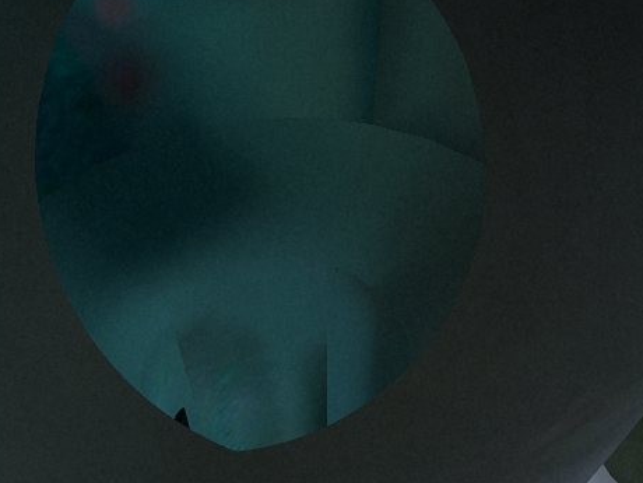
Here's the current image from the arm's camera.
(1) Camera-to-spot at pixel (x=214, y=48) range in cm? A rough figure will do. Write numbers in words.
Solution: Eight centimetres
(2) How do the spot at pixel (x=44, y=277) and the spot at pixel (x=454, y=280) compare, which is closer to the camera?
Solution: The spot at pixel (x=44, y=277)
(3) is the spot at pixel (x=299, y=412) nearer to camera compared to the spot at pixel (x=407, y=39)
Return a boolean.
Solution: False
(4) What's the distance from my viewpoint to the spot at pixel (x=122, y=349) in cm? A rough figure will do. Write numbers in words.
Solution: Seven centimetres
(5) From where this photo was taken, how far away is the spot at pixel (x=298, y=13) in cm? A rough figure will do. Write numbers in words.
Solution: Eight centimetres
